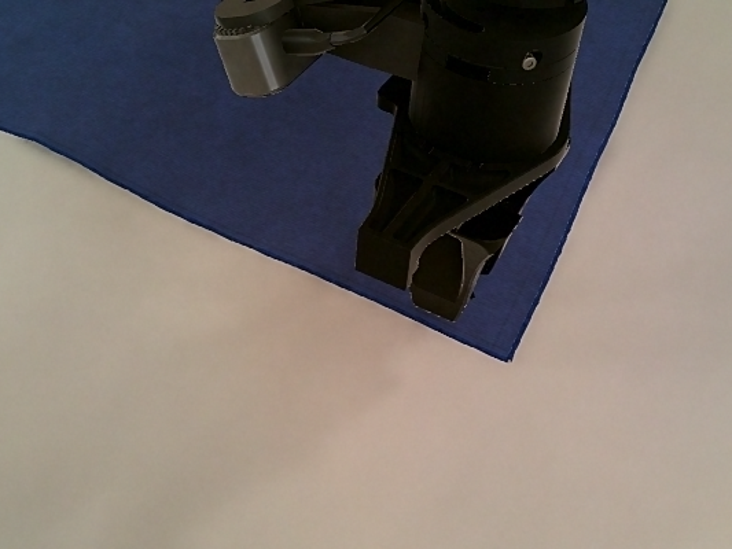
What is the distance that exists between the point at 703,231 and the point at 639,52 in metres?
0.130

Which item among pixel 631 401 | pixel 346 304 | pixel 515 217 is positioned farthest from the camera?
pixel 346 304

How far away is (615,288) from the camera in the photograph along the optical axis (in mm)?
490

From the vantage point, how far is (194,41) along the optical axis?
60.1cm

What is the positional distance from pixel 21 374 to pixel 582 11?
29.0 centimetres

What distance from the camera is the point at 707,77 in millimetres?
576

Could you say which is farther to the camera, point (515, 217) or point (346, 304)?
point (346, 304)

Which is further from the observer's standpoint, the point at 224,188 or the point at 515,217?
the point at 224,188

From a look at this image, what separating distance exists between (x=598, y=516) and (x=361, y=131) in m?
0.240

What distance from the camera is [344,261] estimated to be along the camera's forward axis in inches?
19.78

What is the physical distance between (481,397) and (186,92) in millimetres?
247

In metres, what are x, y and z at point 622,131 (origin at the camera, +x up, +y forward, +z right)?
(0.076, 0.553, 0.137)

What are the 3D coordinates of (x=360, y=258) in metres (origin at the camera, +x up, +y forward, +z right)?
(0.005, 0.352, -0.002)

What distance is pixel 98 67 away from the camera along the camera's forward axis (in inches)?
23.18

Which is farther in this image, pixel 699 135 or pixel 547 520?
pixel 699 135

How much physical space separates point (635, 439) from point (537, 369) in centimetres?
5.2

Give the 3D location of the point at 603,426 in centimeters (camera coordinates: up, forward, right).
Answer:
(-6.5, 44.7, 10.2)

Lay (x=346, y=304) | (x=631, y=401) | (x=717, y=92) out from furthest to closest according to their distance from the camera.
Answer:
(x=717, y=92) → (x=346, y=304) → (x=631, y=401)

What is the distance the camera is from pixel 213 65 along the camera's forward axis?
588mm

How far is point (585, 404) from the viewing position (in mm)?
453

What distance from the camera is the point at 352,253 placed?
0.505 meters

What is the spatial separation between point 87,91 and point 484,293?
255 millimetres

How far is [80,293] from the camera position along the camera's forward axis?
0.494 m
